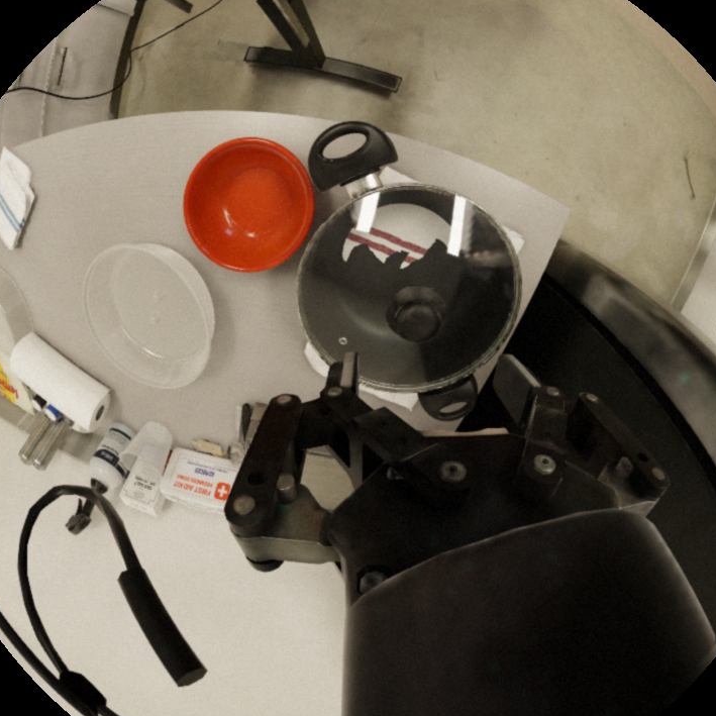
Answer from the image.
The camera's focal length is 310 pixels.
the red bowl near x=244, y=194 / the sea salt box near x=133, y=488 distance: 67.3 cm
the glass lid near x=396, y=306 depth value: 29.4 cm
the black pot near x=383, y=151 depth value: 23.8 cm
farther from camera (the sea salt box near x=133, y=488 vs pixel x=165, y=206): The sea salt box near x=133, y=488
the paper towel roll near x=88, y=408 distance from lens: 48.9 cm
est. distance the black pot near x=383, y=151 to the paper towel roll near x=88, y=408: 71.0 cm
Euclidean the glass lid near x=396, y=306–the clear container near x=156, y=327: 42.8 cm
shallower of the red bowl near x=244, y=194 and the clear container near x=156, y=327: The red bowl
